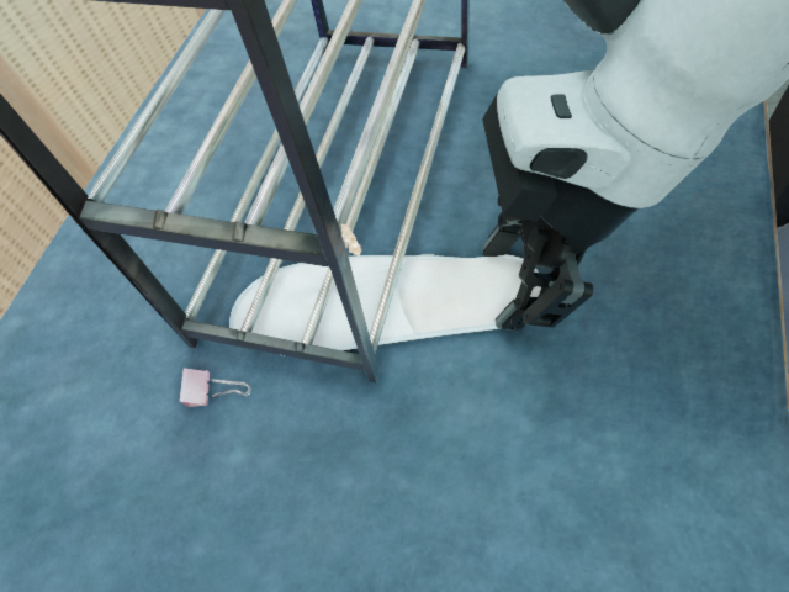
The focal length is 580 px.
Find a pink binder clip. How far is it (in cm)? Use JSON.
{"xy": [199, 389], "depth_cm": 51.3}
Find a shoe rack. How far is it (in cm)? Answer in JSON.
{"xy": [335, 237], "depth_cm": 33.2}
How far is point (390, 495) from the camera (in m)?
0.452
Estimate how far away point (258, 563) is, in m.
0.439
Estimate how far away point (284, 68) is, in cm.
24.1
